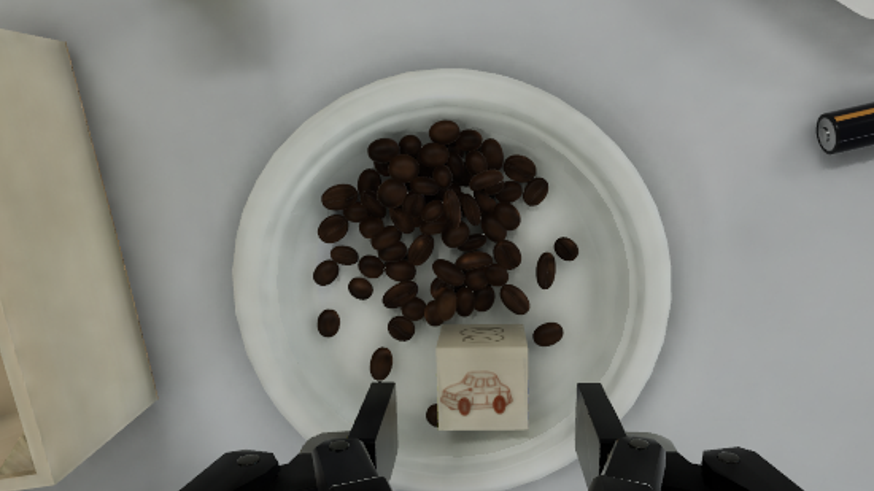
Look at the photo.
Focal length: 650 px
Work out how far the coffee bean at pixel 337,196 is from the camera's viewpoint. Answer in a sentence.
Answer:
That's 0.224 metres.
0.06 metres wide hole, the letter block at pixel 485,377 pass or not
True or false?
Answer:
True
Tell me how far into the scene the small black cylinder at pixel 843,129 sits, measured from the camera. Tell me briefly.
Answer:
0.215 metres or so.
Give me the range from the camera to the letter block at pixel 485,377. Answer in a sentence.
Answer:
I'd estimate 0.213 metres.
